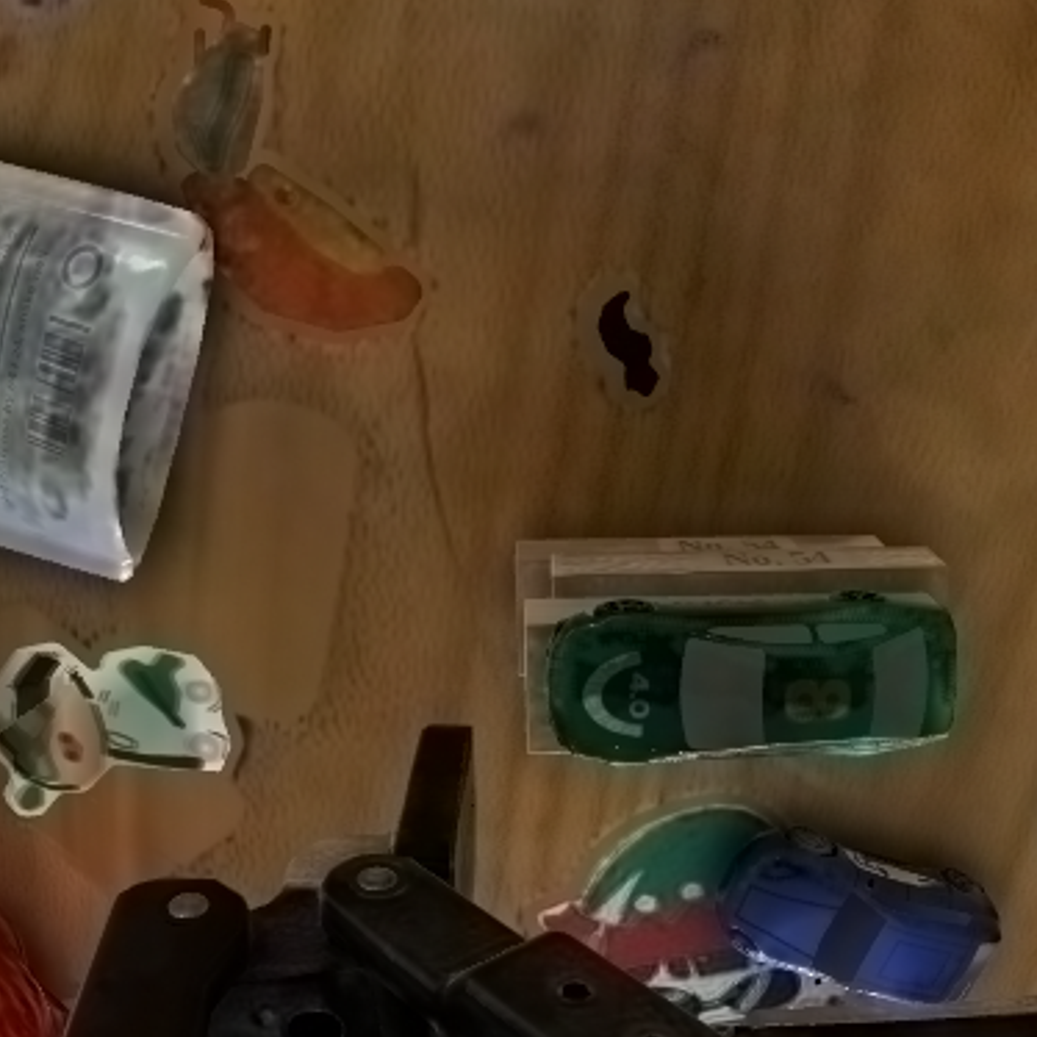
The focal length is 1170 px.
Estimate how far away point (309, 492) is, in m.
0.23
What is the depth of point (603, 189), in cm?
21.7
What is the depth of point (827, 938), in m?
0.25
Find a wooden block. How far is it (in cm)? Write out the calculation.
Position in the image: (664, 575)
Edges: (552, 568), (947, 576)
Size in pixels = √((947 − 552)² + (576 − 568)²) = 395 px
True size ≈ 7.5 cm
Depth = focal length × true size ÷ size in pixels = 1170 × 7.5 ÷ 395 = 22.2 cm
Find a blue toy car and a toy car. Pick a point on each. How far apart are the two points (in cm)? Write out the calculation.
Blue toy car: at (910, 941), depth ≈ 24.7 cm
Toy car: at (786, 664), depth ≈ 18.3 cm
Offset across the image ≈ 7.8 cm
Depth offset = 24.7 − 18.3 = 6.4 cm
Distance = √(offset across the image² + depth offset²) = √(7.8² + 6.4²) = 10.1 cm
